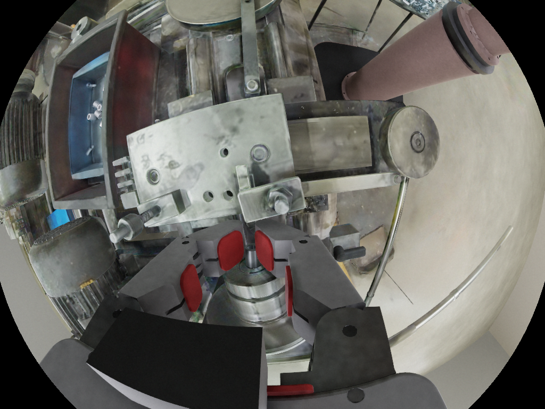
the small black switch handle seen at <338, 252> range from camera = 464 mm
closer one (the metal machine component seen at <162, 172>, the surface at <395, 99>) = The metal machine component seen at <162, 172>
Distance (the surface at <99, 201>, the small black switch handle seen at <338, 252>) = 524 mm
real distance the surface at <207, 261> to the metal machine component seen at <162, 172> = 109 mm
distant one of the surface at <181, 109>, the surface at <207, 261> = The surface at <181, 109>
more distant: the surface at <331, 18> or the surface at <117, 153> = The surface at <331, 18>
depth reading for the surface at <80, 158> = 278 mm
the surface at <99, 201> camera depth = 232 mm
